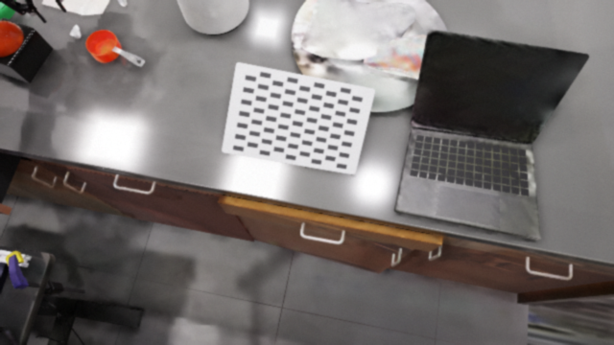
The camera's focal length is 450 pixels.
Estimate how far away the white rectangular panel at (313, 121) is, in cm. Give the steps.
True size ≈ 30.7 cm
Edges: (229, 107), (365, 130)
Size in the image = √((365 − 229)² + (130 − 107)²) = 138 px
Depth = focal length × true size / size in the image = 450 × 30.7 / 138 = 100.1 cm
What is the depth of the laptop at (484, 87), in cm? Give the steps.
True size ≈ 30.0 cm
Edges: (418, 77), (561, 99)
Size in the image = √((561 − 418)² + (99 − 77)²) = 145 px
Depth = focal length × true size / size in the image = 450 × 30.0 / 145 = 93.1 cm
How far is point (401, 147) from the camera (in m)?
1.003
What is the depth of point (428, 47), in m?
0.926
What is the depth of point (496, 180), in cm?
96.0
